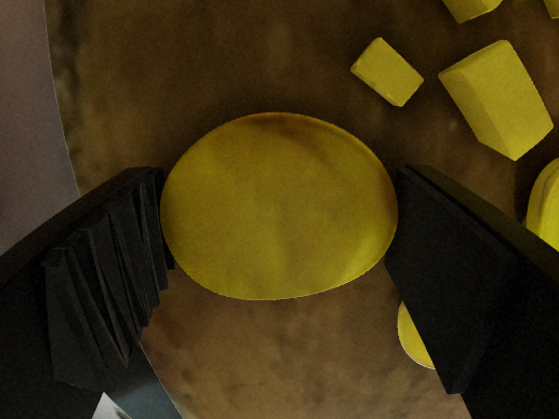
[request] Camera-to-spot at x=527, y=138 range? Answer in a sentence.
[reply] The distance between the lens and the spot at x=527, y=138 is 7.0 cm.
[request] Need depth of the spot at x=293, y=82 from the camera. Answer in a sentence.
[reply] The image puts the spot at x=293, y=82 at a depth of 8.6 cm.
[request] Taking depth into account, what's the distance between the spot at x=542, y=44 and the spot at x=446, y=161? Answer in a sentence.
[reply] Going straight from the spot at x=542, y=44 to the spot at x=446, y=161 covers 5.6 cm.
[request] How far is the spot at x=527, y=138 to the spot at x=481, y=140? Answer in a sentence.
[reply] The spot at x=481, y=140 lies at a distance from the spot at x=527, y=138 of about 1.7 cm.
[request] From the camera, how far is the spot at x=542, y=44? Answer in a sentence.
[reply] The image puts the spot at x=542, y=44 at a depth of 7.7 cm.
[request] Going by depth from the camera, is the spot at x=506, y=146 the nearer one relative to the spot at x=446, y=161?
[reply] yes
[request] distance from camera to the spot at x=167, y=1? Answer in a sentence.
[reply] The distance between the camera and the spot at x=167, y=1 comes out to 7.8 cm.
